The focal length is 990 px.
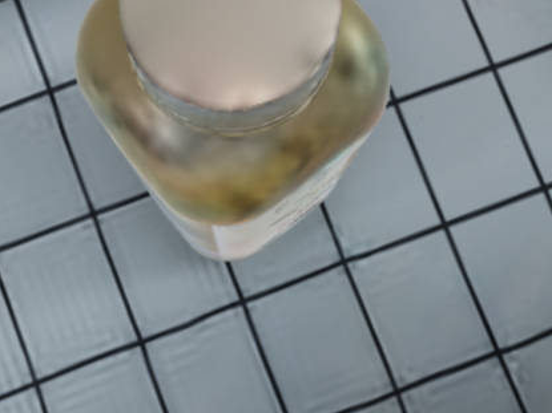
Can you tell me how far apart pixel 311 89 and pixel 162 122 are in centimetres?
3.2

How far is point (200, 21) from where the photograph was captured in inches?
6.88

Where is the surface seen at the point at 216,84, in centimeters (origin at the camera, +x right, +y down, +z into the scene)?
(-1.1, -2.2, 17.4)

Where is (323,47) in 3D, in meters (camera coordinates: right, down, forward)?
(0.008, -0.028, 0.175)

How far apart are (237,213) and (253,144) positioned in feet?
0.063

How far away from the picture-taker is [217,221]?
0.215 m

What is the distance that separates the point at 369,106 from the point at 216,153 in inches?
1.38

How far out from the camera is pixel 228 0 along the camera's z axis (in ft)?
0.576

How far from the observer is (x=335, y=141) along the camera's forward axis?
20.9 cm

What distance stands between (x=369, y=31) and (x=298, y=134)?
2.8cm

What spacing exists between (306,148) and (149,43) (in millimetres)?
45

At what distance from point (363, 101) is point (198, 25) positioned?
0.047 m

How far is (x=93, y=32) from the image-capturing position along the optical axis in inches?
8.09

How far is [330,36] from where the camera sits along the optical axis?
0.175m

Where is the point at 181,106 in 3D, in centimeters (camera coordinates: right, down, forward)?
(-1.7, -1.8, 18.1)

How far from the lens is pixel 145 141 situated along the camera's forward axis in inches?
7.99

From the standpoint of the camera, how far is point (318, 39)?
175 millimetres

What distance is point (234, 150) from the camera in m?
0.199
